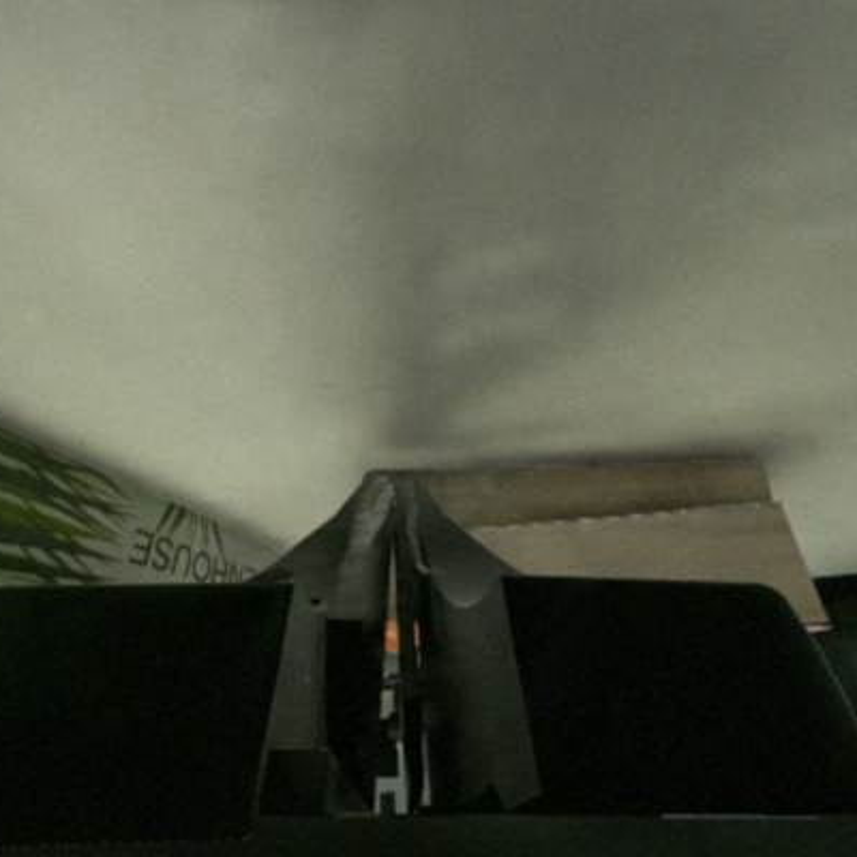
jaw tips to the surface at (99, 489) forward along the tool axis (m): 0.009
sideways offset of the surface at (99, 489) from fingertips (m; count right as positive): -0.096
sideways alignment to the surface at (386, 376) (m; use signs: + is right): -0.003
